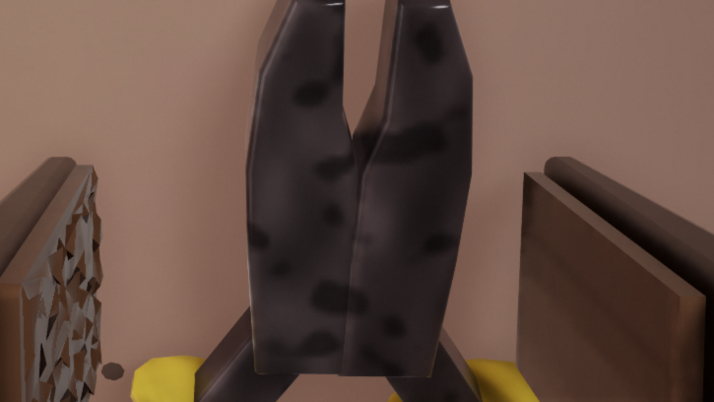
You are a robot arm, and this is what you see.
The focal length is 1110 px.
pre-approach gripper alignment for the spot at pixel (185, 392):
left 0.6 in, down 0.8 in
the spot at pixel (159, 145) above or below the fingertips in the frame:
above
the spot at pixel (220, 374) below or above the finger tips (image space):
below
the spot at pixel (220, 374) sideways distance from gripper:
left 0.4 in
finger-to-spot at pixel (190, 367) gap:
1.1 in
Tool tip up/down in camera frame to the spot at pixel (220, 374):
down
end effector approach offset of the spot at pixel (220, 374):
0.2 in
